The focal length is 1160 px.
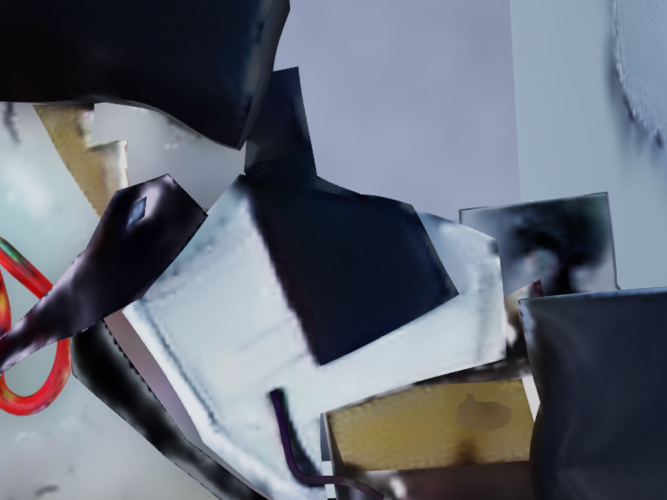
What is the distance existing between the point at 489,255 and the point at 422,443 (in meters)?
0.116

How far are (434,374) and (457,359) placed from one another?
1.5 cm

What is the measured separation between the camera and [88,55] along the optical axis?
2.011ft

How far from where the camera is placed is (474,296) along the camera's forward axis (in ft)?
2.172

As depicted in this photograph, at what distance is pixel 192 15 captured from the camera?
61.4cm

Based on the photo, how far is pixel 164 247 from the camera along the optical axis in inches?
25.39

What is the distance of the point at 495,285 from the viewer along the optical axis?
661 millimetres

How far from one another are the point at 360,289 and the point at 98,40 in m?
0.201

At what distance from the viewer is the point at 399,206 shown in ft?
2.189

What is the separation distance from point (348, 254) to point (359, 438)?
4.21 inches

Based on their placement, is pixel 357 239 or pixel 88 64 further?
pixel 357 239

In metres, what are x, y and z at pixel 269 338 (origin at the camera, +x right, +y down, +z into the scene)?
(-0.037, 0.051, 0.671)

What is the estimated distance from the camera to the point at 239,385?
2.201 feet

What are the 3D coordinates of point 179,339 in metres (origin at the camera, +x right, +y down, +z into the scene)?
(-0.089, 0.052, 0.669)

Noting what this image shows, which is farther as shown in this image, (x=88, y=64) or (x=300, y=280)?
(x=300, y=280)

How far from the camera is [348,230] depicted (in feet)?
2.204

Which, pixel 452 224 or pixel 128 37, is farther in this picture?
pixel 452 224
